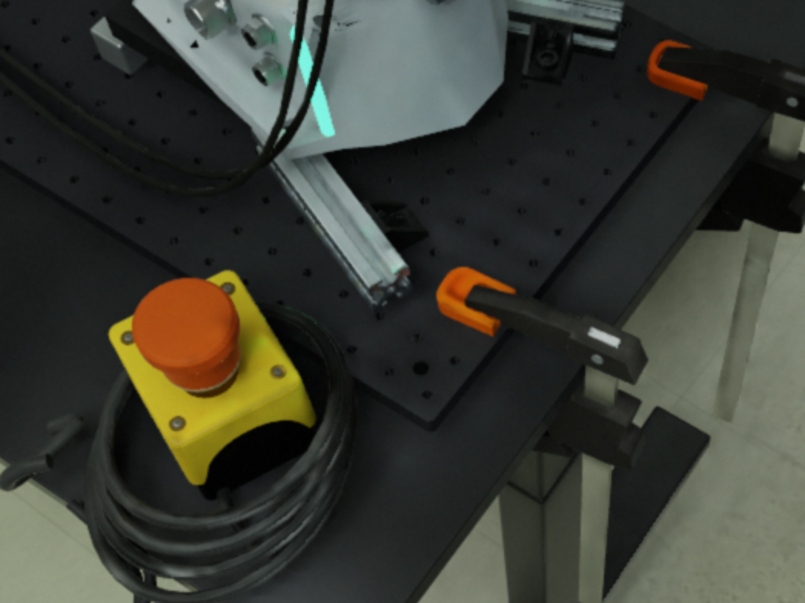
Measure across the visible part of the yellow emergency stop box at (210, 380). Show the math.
Physical size: about 7.2 cm
Opposite edges: (150, 415), (278, 342)
Apparent size = sqrt((278 - 150)^2 + (415 - 342)^2) = 147 px
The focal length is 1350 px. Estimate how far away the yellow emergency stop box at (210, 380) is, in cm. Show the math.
Distance = focal length * physical size / apparent size = 1350 * 7.2 / 147 = 66.1 cm
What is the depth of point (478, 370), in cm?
74.3
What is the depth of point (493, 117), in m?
0.81
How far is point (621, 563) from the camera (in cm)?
157.6
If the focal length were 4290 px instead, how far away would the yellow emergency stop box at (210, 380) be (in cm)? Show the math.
Distance = focal length * physical size / apparent size = 4290 * 7.2 / 147 = 210.1 cm
